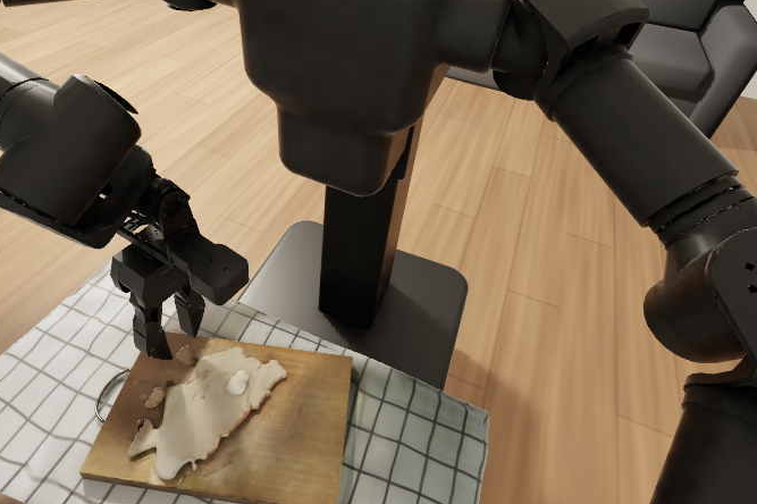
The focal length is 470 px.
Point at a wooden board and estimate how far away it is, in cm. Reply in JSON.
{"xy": [295, 469], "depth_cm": 56.5}
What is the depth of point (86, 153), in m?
0.388
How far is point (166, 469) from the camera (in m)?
0.551
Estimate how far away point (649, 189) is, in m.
0.399
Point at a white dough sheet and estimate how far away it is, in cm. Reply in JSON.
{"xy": [204, 416], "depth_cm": 59.9}
